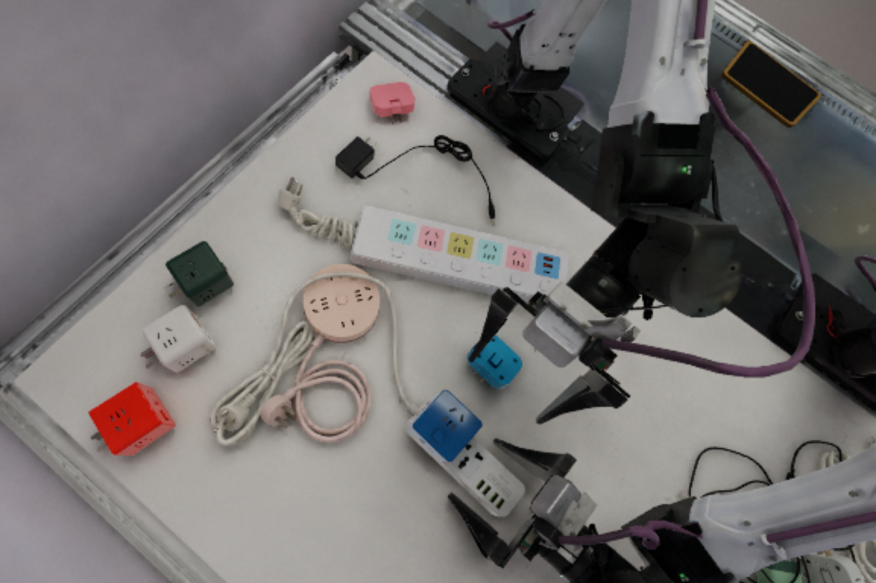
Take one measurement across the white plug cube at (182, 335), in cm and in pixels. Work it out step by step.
Real size ≈ 8.0 cm
Opposite edges: (148, 358), (201, 323)
Size in pixels = √((201 - 148)² + (358 - 323)²) = 64 px
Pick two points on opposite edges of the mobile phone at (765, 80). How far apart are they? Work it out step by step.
Real size ≈ 15.0 cm
Opposite edges: (735, 57), (806, 112)
Size in pixels = √((806 - 735)² + (112 - 57)²) = 90 px
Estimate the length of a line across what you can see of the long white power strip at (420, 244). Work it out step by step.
Real size ≈ 8.2 cm
Opposite edges: (412, 276), (427, 220)
Size in pixels = √((427 - 412)² + (276 - 220)²) = 58 px
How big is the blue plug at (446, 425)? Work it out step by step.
Real size ≈ 6.8 cm
Opposite edges: (425, 447), (465, 407)
Size in pixels = √((465 - 425)² + (447 - 407)²) = 57 px
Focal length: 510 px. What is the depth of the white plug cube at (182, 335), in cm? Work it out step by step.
Distance = focal length × real size / size in pixels = 510 × 8.0 / 64 = 63.8 cm
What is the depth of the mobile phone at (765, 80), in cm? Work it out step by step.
Distance = focal length × real size / size in pixels = 510 × 15.0 / 90 = 85.0 cm
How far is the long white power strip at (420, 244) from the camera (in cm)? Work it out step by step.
Distance = focal length × real size / size in pixels = 510 × 8.2 / 58 = 72.1 cm
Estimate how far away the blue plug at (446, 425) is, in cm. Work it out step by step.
Distance = focal length × real size / size in pixels = 510 × 6.8 / 57 = 60.8 cm
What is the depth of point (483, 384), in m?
0.685
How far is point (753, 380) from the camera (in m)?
0.724
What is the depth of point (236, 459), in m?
0.629
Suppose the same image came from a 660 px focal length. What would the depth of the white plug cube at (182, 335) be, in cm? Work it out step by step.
Distance = focal length × real size / size in pixels = 660 × 8.0 / 64 = 82.5 cm
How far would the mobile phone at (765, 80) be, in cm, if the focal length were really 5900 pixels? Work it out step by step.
Distance = focal length × real size / size in pixels = 5900 × 15.0 / 90 = 983.3 cm
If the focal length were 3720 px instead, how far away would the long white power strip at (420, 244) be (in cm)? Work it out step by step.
Distance = focal length × real size / size in pixels = 3720 × 8.2 / 58 = 525.9 cm
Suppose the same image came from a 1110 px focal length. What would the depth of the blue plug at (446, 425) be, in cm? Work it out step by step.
Distance = focal length × real size / size in pixels = 1110 × 6.8 / 57 = 132.4 cm
